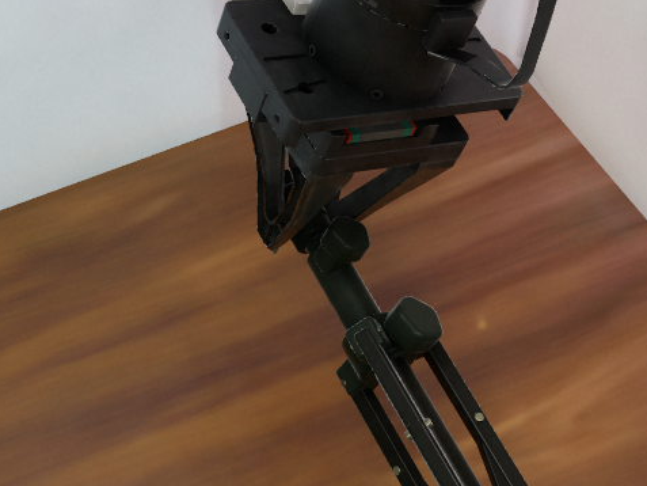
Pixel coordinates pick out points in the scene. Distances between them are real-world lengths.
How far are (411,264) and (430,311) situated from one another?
0.500 ft

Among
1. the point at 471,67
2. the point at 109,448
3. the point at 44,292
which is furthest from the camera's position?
the point at 44,292

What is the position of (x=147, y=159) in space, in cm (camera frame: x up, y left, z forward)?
(4.1, 8.7, 77.5)

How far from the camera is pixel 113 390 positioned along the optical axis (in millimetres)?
692

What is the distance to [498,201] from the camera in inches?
30.45

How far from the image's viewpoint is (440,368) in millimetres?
599

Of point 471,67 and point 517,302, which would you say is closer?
point 471,67

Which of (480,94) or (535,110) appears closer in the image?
(480,94)

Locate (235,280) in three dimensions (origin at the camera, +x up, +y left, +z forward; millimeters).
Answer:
(-17, 41, 733)

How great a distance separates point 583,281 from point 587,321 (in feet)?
0.07

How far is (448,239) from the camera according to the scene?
2.483 feet

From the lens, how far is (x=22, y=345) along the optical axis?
0.70 m

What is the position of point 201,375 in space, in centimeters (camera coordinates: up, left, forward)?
(-5.9, 5.4, 70.0)

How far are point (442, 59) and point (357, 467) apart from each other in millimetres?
213

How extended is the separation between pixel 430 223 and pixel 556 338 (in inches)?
3.36

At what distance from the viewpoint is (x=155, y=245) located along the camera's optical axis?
29.25 inches

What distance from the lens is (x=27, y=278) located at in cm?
72.6

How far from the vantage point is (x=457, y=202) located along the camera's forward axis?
771 mm

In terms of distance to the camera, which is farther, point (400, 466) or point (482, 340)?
point (482, 340)

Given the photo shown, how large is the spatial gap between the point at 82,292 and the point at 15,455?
89mm

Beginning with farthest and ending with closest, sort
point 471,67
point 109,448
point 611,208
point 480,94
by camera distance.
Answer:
point 611,208 > point 109,448 > point 480,94 > point 471,67

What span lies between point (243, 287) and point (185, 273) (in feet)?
0.09

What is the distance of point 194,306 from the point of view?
72.3 cm
